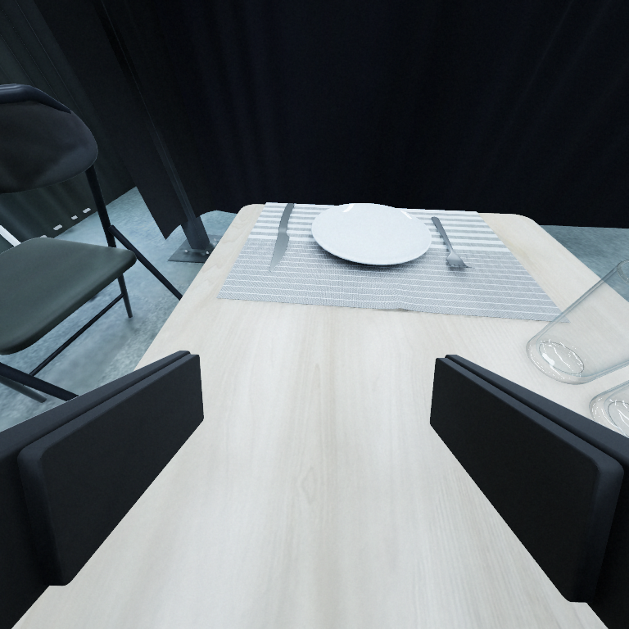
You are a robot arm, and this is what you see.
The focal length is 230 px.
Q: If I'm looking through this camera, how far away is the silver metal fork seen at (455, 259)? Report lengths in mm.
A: 360
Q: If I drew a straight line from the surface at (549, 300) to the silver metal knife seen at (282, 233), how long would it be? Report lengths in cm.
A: 41.1
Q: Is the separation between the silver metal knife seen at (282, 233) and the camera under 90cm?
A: Yes
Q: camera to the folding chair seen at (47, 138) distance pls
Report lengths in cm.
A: 39.7
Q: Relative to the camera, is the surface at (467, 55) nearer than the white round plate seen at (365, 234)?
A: No
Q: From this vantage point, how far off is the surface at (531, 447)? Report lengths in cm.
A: 3.8
